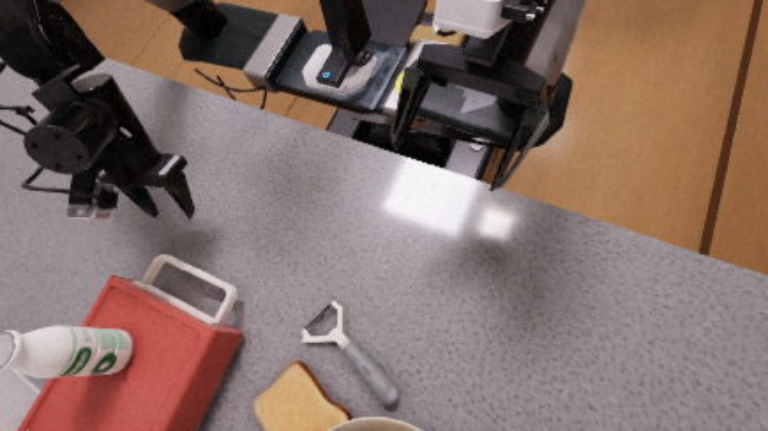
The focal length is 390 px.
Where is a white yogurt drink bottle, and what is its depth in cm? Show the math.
Position in the image: (97, 352)
Opposite edges: (58, 327), (58, 377)
Span in the image = 377 − 327 = 50 px
Physical span ≈ 5.1 cm
Distance from the camera = focal length × physical span / span in the image = 390 × 5.1 / 50 = 39.8 cm
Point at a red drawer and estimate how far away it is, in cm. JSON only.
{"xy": [184, 366], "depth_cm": 46.3}
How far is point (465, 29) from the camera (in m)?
0.248
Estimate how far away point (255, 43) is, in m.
0.781
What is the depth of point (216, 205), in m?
0.636
